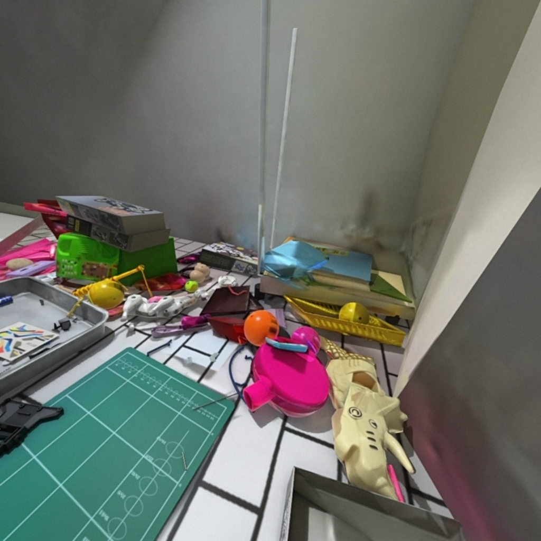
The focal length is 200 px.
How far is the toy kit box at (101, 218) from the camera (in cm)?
51.2
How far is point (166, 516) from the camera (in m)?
0.188
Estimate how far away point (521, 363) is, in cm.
16.4
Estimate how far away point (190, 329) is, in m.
0.399
